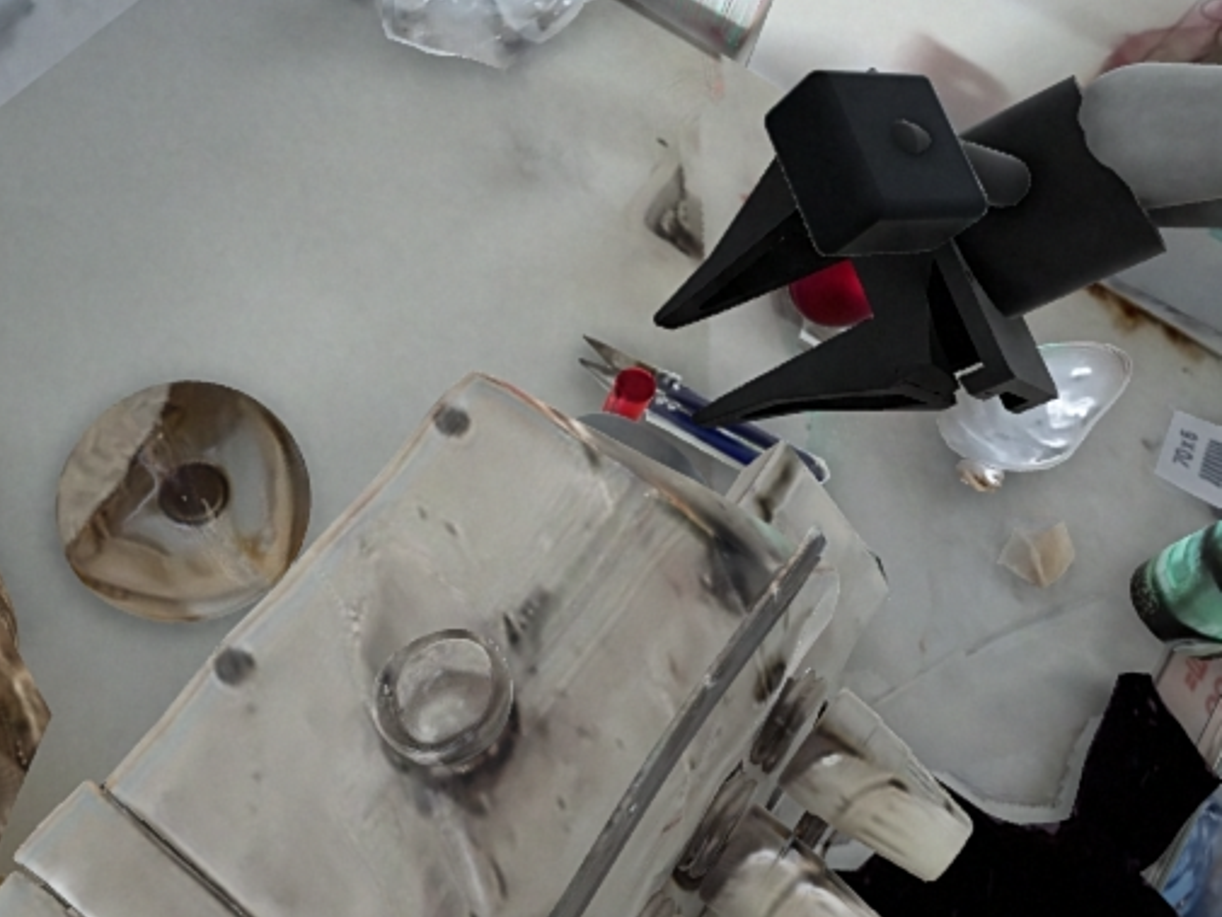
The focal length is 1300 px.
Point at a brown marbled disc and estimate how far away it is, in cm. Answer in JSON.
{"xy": [194, 504], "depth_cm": 47.9}
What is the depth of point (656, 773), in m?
0.235
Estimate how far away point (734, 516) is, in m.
0.292
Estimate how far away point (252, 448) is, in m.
0.492
